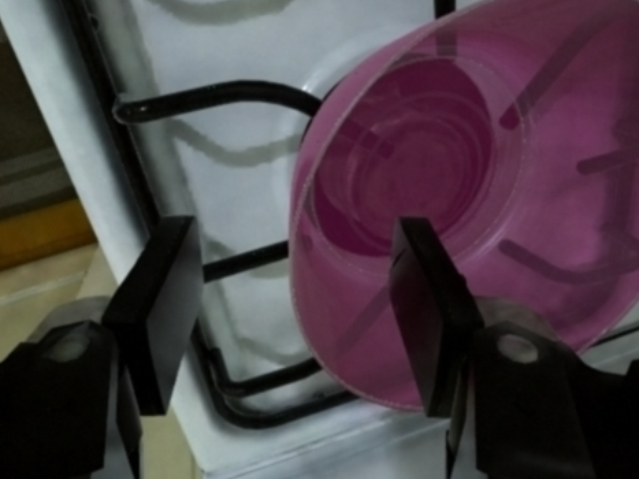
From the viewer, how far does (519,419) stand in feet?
0.173

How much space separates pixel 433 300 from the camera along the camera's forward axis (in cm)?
7.5

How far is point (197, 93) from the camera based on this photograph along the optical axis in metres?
0.123

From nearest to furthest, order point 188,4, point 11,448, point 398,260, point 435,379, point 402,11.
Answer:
point 11,448, point 435,379, point 398,260, point 188,4, point 402,11

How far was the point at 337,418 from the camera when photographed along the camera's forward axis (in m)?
0.242

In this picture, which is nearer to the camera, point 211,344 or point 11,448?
point 11,448

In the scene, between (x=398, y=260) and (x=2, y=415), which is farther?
(x=398, y=260)

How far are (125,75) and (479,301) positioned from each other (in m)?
0.141

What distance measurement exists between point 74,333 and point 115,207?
109mm

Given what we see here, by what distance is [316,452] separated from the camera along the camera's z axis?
243 millimetres

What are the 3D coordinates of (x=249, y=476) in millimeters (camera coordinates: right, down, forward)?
(-37, 124, 237)

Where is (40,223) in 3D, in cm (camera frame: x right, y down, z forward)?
(-67.2, -3.9, 101.8)

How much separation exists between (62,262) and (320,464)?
1000 mm

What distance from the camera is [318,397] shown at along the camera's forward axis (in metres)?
0.238

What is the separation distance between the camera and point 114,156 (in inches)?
6.03

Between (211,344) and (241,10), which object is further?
(211,344)

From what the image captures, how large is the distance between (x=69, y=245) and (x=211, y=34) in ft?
3.516

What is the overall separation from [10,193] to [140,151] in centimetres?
103.3

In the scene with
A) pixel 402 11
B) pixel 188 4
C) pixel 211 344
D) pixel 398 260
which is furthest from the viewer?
pixel 211 344

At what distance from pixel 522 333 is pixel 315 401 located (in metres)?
0.187

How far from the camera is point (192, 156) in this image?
0.183 metres

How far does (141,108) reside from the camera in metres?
0.121

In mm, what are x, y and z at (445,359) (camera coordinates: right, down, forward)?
(20, 19, 73)
